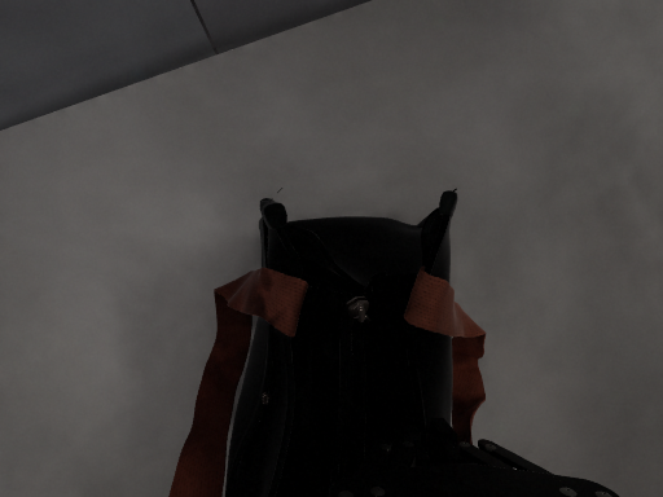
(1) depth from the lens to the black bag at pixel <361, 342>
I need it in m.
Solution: 0.178 m.
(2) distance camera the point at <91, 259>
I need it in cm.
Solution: 36.4 cm.
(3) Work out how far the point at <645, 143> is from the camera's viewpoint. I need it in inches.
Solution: 15.2 in.
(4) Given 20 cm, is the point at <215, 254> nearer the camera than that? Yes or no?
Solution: No.
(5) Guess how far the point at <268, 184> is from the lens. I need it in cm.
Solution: 37.5 cm.
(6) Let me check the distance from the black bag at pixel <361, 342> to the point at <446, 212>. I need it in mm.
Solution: 73 mm.
